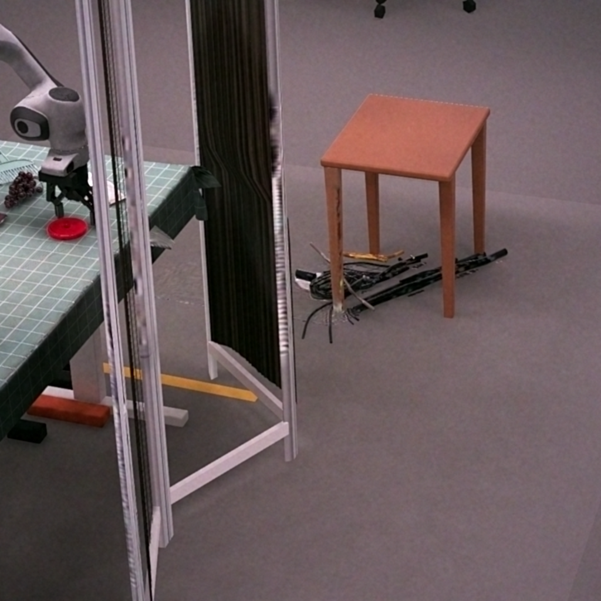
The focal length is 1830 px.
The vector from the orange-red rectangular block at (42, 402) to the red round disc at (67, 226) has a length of 0.76 m.
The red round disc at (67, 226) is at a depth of 4.36 m.
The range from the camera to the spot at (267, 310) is 4.74 m.
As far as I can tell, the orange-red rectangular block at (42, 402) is 4.95 m from the camera.
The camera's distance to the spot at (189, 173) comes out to 4.63 m.
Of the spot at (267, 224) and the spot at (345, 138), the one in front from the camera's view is the spot at (267, 224).
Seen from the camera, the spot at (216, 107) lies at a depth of 4.56 m.
